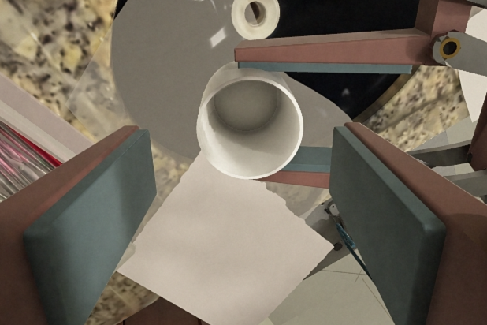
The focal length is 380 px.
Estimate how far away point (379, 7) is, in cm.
44.7
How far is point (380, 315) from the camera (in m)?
1.624
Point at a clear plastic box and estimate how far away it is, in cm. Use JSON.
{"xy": [68, 144], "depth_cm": 30.8}
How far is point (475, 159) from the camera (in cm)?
15.3
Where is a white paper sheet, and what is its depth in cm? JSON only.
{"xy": [194, 238], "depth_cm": 43.8}
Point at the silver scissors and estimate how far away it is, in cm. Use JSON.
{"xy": [28, 172], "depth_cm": 34.8}
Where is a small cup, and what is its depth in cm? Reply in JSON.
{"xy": [268, 129], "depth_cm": 17.1}
